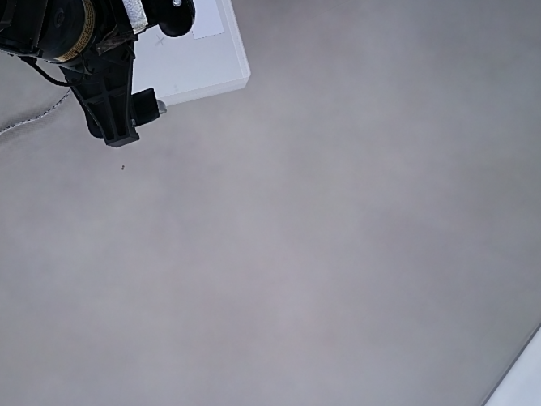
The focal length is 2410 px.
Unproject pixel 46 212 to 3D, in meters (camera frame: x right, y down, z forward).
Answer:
(-0.176, 0.008, 1.892)

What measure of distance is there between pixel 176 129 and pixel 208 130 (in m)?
0.026

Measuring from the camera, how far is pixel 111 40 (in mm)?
1688

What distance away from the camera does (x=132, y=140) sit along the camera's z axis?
5.745ft

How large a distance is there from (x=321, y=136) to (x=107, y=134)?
23.9 centimetres

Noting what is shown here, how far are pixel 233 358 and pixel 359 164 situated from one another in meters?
0.187

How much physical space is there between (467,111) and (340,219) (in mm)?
138

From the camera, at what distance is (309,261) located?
6.243 ft

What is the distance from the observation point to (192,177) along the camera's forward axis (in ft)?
6.262

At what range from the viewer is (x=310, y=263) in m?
1.902

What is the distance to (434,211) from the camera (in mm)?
1920

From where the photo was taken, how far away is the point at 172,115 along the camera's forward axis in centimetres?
191.8

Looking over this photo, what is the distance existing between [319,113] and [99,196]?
0.621ft

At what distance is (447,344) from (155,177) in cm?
26.6

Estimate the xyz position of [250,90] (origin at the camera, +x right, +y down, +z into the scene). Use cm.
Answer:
(-1.6, -9.0, 192.8)

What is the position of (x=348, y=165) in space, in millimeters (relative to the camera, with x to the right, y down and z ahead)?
(62, -30, 1922)

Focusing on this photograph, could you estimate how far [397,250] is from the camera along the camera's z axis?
1.911m

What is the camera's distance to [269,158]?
1.917 m
